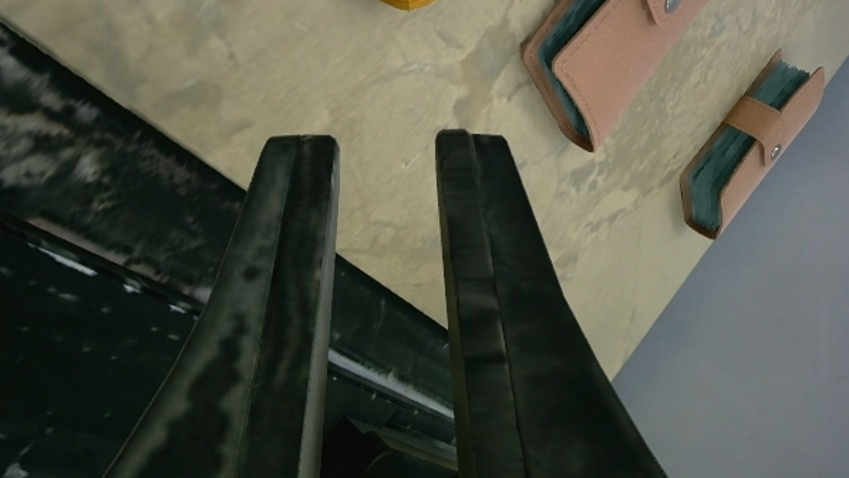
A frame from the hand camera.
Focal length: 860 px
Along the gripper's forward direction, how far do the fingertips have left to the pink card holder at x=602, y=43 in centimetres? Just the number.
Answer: 17.4
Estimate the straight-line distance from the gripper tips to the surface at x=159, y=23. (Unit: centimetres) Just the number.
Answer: 10.4
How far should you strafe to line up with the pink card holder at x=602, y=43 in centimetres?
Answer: right by 7.6
